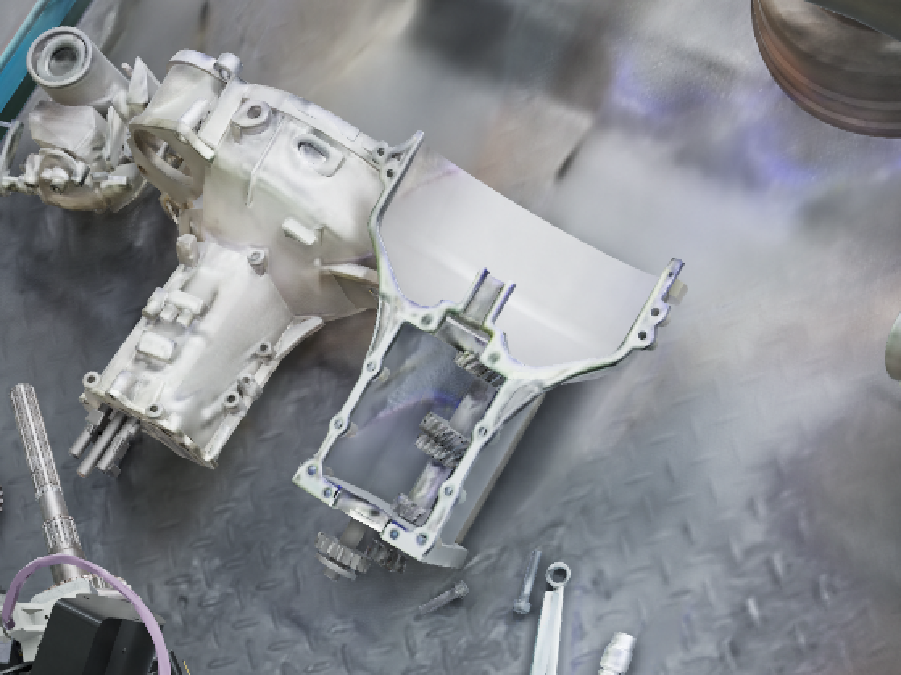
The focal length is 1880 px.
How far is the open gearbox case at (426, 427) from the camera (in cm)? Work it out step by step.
Real size ≈ 34.6 cm
Opposite edges: (351, 579), (533, 214)
Apparent size = √((533 − 351)² + (579 − 214)²) = 408 px
Depth = focal length × real size / apparent size = 1880 × 34.6 / 408 = 159.4 cm
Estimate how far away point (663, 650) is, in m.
1.46
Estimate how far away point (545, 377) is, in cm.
143.3
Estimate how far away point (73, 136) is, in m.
1.70
